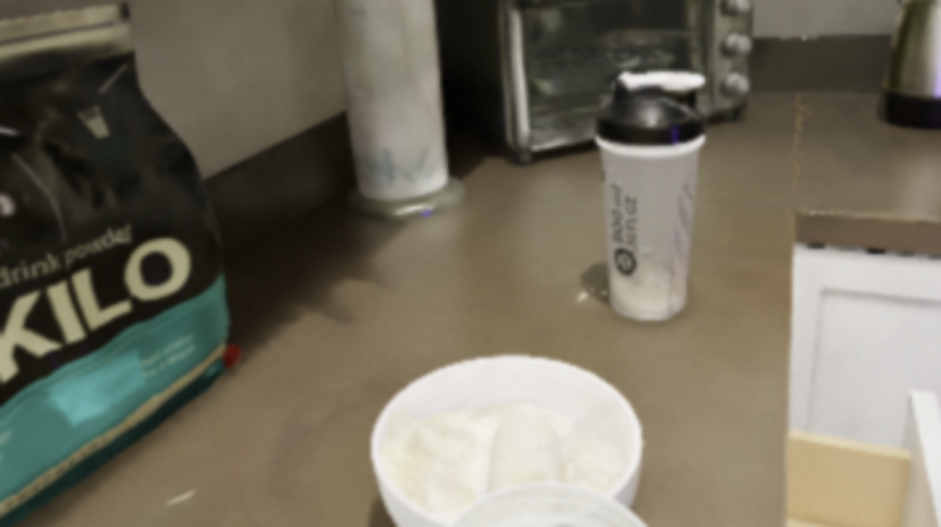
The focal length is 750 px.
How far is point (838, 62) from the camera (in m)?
1.396
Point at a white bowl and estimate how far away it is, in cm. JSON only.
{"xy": [523, 374], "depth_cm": 53.3}
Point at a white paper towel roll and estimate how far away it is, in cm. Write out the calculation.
Location: (414, 141)
Edge pixels: (344, 92), (439, 82)
Apparent size = sqrt((439 - 344)^2 + (92 - 82)^2) = 96 px
True size ≈ 12.4 cm
Depth = focal length * true size / apparent size = 750 * 12.4 / 96 = 96.9 cm
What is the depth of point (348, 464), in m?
0.546
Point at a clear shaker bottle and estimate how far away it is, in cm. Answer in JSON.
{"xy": [653, 181], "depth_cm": 64.1}
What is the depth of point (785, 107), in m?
1.348
